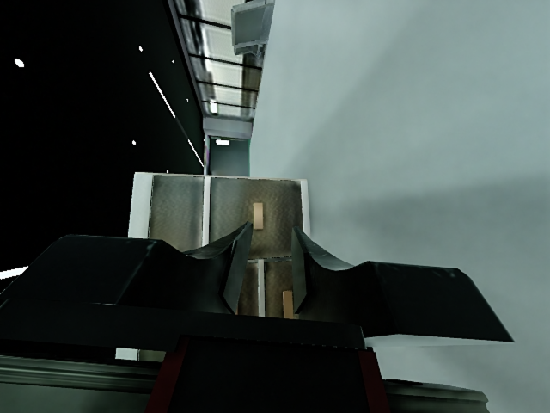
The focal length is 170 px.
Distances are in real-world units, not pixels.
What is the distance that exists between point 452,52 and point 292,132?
0.254 meters

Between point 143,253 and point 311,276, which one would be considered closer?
point 143,253

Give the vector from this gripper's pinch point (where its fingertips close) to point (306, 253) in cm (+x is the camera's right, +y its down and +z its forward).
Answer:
(1.9, 1.1, -5.5)

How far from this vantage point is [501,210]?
0.225ft

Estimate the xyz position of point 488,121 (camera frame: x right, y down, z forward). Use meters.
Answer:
(0.092, -0.037, 0.072)

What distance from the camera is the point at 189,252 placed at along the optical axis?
0.072 meters

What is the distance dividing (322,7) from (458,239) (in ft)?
0.983

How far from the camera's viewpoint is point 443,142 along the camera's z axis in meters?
0.088

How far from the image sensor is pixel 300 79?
0.285 meters

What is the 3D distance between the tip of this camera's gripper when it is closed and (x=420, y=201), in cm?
10.1

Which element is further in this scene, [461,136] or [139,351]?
[139,351]

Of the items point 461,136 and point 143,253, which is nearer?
point 143,253

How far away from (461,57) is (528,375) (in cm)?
13.7

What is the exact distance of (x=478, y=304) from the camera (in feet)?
0.096

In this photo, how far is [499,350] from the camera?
69mm

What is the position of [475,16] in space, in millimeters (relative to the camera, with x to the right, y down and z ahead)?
(92, -87, 76)

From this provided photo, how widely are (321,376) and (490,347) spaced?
10.5 cm

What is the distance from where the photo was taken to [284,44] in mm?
376

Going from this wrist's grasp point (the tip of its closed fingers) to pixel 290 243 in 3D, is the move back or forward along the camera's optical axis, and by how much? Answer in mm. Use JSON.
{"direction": "forward", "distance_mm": 88}

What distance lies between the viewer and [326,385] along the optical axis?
0.023m

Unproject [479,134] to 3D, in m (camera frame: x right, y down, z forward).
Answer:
(0.092, -0.032, 0.075)

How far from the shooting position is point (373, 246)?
13.2cm

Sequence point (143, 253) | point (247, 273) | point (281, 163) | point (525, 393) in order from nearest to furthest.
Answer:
point (143, 253) → point (525, 393) → point (247, 273) → point (281, 163)

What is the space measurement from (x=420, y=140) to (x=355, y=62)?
0.109m

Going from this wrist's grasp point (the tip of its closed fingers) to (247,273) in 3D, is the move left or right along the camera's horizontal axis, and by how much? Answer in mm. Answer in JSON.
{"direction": "left", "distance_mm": 33}

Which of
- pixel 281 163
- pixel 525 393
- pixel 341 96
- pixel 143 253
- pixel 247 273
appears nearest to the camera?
pixel 143 253
